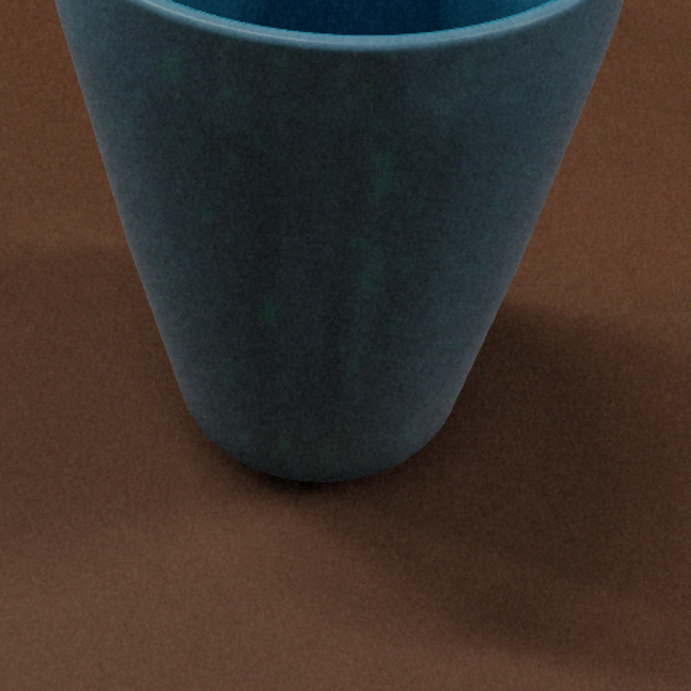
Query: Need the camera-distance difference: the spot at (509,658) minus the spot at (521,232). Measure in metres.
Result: 0.023 meters behind.
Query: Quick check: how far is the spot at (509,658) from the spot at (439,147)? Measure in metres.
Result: That's roughly 0.096 meters.
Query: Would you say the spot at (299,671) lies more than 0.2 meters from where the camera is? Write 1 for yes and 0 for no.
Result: 0
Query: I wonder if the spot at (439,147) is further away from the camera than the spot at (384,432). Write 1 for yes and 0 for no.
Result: 0
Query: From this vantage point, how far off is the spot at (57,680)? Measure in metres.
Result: Roughly 0.162 meters.
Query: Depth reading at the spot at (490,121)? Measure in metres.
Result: The depth is 0.115 meters.
